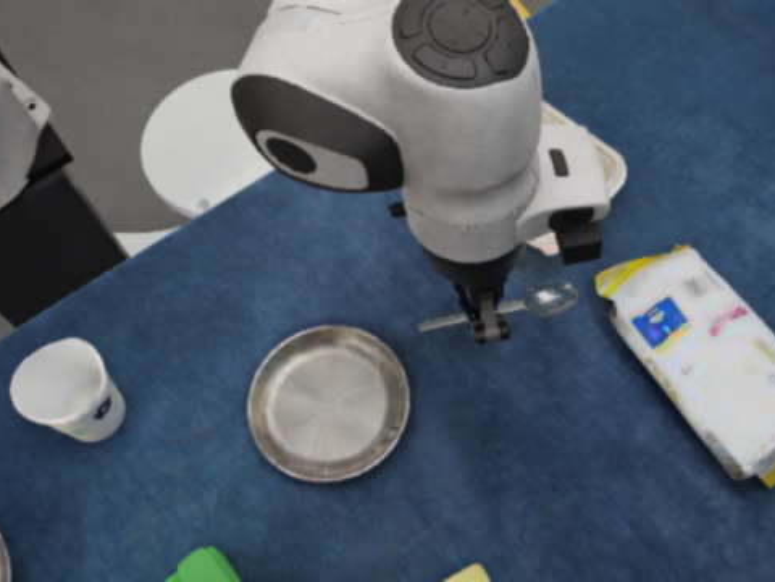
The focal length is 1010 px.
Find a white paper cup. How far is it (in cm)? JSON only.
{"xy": [49, 375], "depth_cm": 83.5}
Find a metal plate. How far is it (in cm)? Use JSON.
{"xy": [304, 398], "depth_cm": 86.7}
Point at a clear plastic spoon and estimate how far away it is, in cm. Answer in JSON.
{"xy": [533, 301], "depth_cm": 82.7}
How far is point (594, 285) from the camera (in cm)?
90.0
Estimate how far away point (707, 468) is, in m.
0.82
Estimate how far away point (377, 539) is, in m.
0.81
